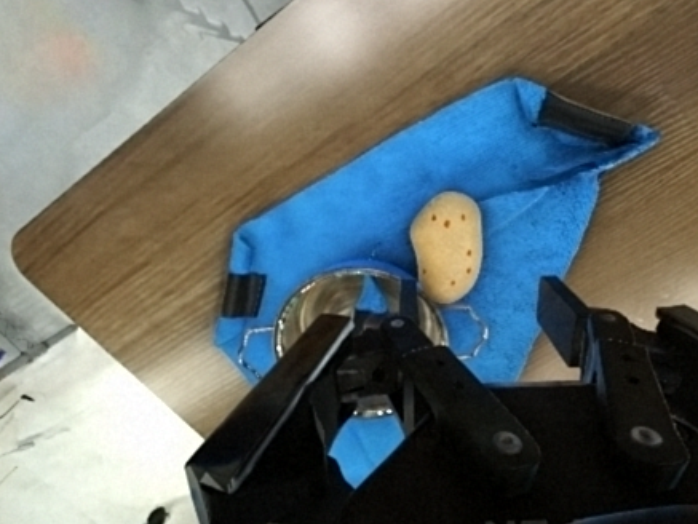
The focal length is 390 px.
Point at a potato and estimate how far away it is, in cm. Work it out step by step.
Location: (436, 248)
Edges: (443, 193), (450, 301)
Size in the image = √((450 - 443)² + (301 - 193)²) = 108 px
Real size ≈ 5.9 cm
Distance = focal length × real size / size in the image = 390 × 5.9 / 108 = 21.3 cm
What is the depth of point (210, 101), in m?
0.21
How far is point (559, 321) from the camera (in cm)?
14.4
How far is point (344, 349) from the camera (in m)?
0.11
